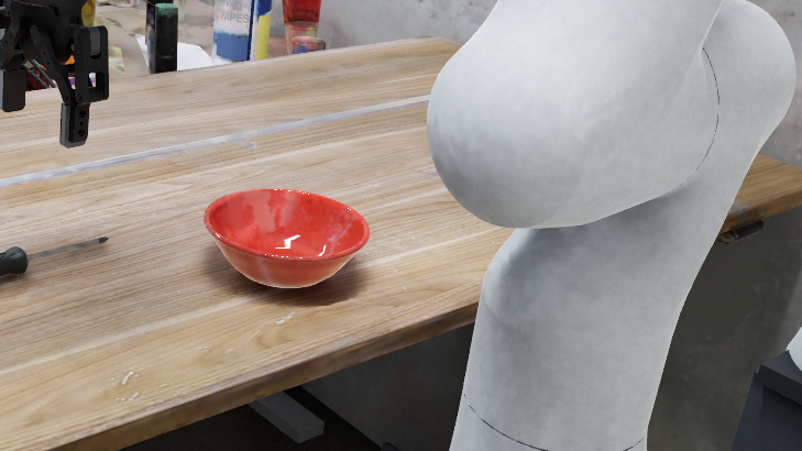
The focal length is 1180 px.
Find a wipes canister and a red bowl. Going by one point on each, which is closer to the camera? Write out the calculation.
Wipes canister: pixel (239, 6), depth ≈ 214.3 cm
Red bowl: pixel (289, 221), depth ≈ 122.8 cm
Depths: 122.8 < 214.3
Answer: red bowl
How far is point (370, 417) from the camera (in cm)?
242.4
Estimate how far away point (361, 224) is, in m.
1.176
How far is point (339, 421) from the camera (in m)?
2.541
